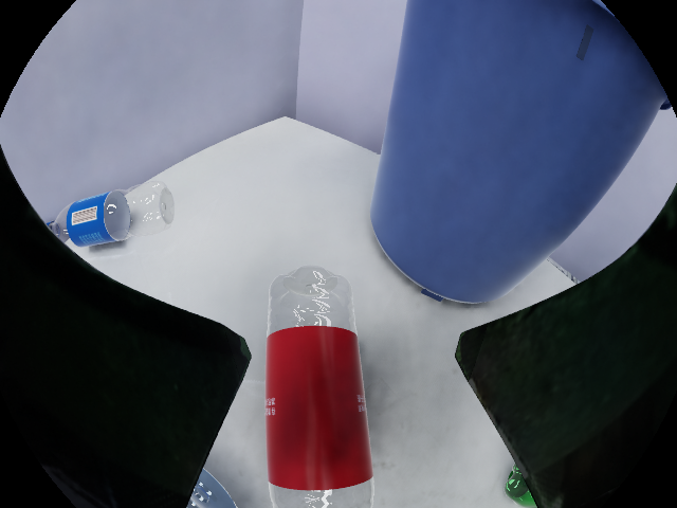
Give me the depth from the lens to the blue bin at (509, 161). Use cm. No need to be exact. 11
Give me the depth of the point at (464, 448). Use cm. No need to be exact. 15
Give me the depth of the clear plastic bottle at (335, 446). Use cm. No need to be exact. 10
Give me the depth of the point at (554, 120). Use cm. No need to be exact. 8
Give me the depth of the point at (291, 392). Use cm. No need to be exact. 12
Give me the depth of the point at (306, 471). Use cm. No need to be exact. 9
